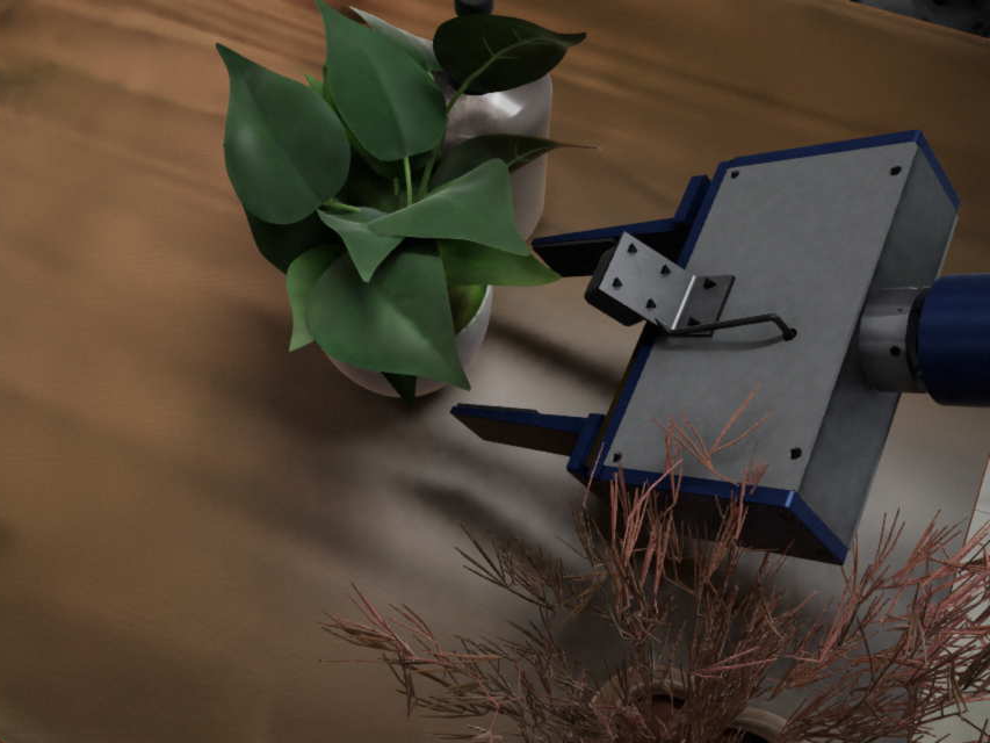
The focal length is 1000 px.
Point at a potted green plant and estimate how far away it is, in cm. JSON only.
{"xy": [404, 233], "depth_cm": 38.9}
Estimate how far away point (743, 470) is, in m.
0.331
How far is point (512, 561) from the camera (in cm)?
33.2
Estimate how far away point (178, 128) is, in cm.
64.2
